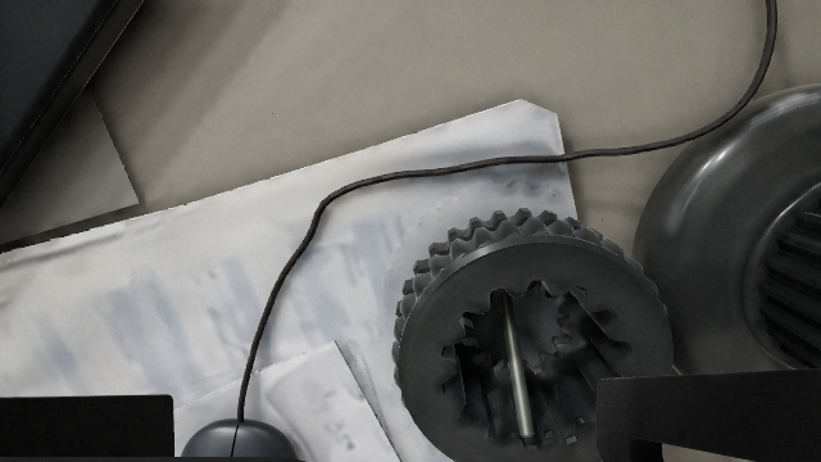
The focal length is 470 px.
the black mouse cable lateral side vs the fingertips ... Right.
lateral correction for the silver metal pin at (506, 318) ... Right by 42 millimeters.
offset from gripper axis to the grey slip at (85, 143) ... Left by 123 millimeters, up by 69 millimeters.
left or right from the jaws to the point at (60, 385) ... Left.
lateral move to align with the point at (563, 170) ... Right by 64 millimeters.
the black mouse cable vert. offset from the gripper's centerline, wrist cam ... Up by 63 millimeters.
